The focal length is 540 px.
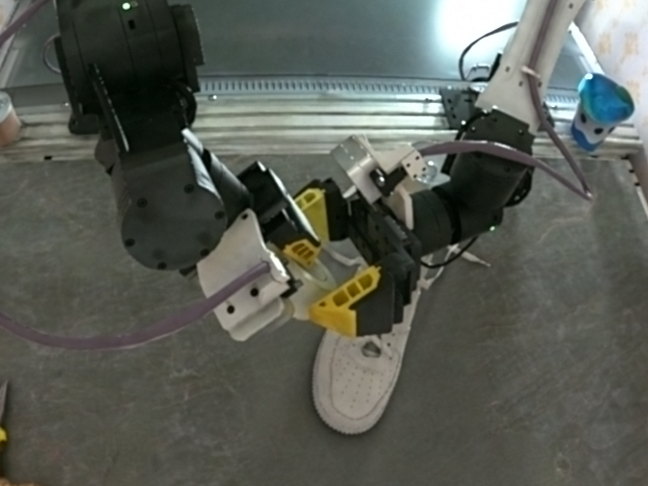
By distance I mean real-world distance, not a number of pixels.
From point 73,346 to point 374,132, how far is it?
2.170ft

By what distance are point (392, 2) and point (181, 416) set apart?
2.830 ft

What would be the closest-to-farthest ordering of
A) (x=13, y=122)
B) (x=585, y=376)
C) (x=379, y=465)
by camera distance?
1. (x=379, y=465)
2. (x=585, y=376)
3. (x=13, y=122)

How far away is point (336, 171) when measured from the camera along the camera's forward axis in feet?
2.56

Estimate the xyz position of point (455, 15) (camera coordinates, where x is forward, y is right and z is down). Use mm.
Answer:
(1012, 276, -457)

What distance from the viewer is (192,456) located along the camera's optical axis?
0.56 metres

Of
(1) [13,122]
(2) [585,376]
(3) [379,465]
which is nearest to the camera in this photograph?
(3) [379,465]

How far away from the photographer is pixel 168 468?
0.56 m

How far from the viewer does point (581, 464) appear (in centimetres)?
59.9

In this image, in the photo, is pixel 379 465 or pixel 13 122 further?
pixel 13 122

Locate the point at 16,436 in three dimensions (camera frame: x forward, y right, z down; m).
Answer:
(0.544, -0.362, 0.237)

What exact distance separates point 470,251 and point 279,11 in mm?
580

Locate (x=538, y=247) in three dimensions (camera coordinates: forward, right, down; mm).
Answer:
(752, 317, 8)

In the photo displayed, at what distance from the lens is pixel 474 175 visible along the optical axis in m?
0.41

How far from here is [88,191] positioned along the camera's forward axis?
0.72 metres

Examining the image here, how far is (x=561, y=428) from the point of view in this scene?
62.1 cm

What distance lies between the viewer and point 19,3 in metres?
0.94

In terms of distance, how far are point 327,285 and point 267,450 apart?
24.9 cm

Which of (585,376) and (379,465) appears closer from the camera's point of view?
(379,465)

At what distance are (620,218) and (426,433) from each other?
488mm

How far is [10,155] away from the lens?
765 mm

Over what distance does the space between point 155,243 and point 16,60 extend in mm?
817
